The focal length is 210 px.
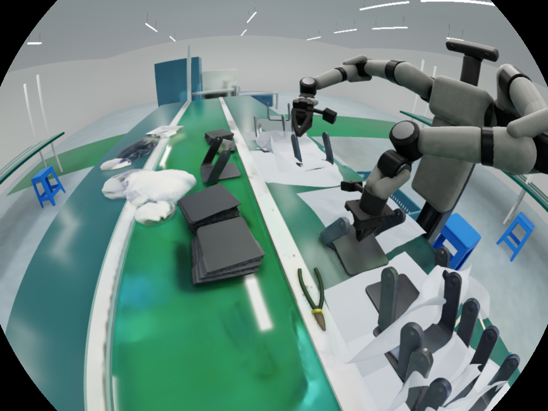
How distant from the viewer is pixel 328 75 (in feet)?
2.130

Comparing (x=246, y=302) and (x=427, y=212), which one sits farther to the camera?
(x=427, y=212)

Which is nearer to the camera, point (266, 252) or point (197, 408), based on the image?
point (197, 408)

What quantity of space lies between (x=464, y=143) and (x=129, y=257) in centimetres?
75.1

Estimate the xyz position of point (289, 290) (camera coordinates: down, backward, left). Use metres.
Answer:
(0.181, -0.410, -0.033)

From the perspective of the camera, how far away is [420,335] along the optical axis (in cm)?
18.6

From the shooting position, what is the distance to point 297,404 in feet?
0.730

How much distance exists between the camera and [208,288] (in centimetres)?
40.3

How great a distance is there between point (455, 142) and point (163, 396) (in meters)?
0.639

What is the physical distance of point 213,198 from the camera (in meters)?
0.575

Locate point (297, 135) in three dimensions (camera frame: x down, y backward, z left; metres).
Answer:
(-0.213, -0.596, -0.070)

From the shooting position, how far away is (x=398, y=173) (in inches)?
12.98

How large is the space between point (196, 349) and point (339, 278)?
1.093ft

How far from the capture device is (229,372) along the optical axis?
0.266 meters

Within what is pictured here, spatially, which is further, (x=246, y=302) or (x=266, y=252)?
(x=266, y=252)

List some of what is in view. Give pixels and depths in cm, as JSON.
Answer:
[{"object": "dark grey plate", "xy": [214, 238], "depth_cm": 47.5}, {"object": "dark rounded bar", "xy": [420, 358], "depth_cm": 16.8}, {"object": "white plastic bag", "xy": [157, 204], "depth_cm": 55.5}]

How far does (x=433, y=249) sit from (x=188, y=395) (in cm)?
70.7

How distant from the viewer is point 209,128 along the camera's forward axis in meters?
1.324
